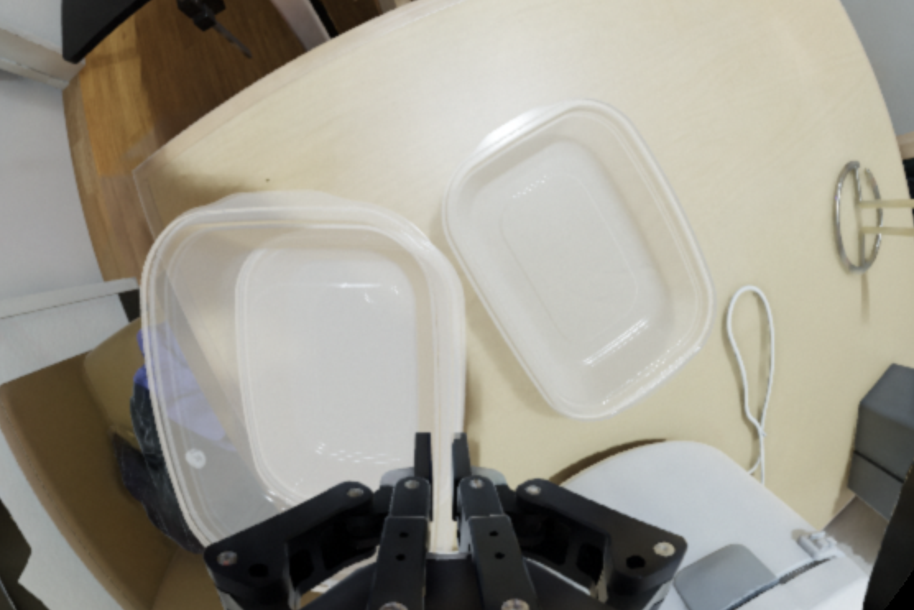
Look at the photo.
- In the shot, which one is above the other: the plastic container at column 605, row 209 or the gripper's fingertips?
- the plastic container at column 605, row 209
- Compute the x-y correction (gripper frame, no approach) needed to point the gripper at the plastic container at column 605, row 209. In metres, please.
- right by 0.130 metres, up by 0.114 metres
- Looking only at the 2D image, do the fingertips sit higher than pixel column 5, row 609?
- yes
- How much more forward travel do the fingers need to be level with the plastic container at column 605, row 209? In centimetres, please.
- 12.9 centimetres
